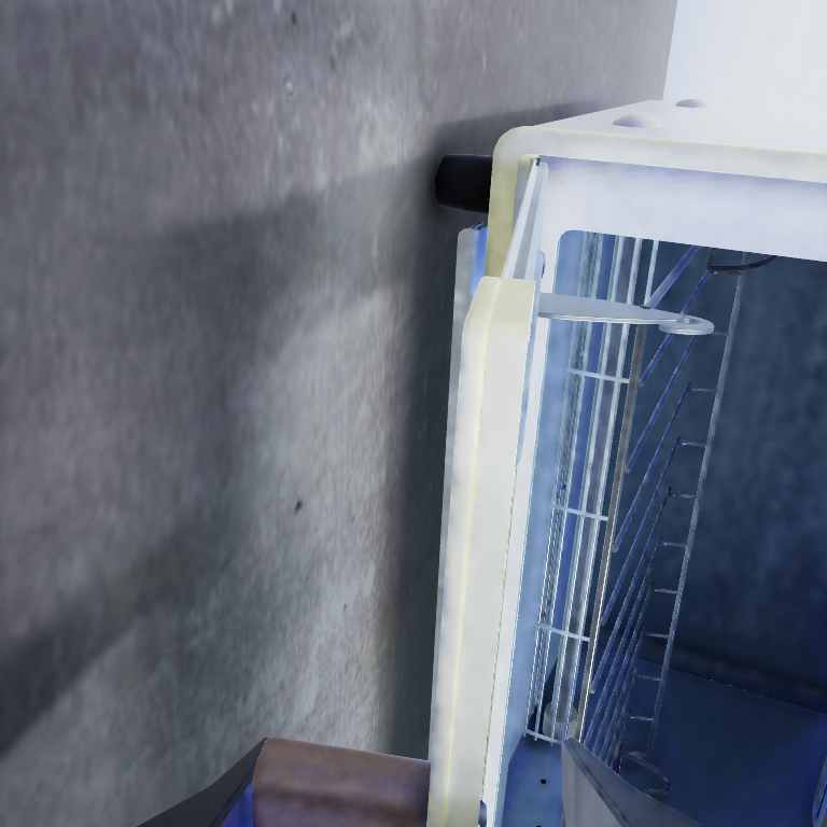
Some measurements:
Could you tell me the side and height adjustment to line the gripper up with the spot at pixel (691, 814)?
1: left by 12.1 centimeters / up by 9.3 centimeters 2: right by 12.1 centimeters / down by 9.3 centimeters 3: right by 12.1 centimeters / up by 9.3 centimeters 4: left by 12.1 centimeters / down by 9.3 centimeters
2
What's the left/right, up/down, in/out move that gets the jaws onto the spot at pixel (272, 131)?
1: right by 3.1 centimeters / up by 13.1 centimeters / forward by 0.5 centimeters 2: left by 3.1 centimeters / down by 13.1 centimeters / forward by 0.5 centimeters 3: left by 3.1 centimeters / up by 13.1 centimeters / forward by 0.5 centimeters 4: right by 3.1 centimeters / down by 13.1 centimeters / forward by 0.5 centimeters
3
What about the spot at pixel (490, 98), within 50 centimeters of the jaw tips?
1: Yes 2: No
1
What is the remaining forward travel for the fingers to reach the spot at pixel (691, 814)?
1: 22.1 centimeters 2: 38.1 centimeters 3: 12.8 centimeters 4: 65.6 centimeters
1
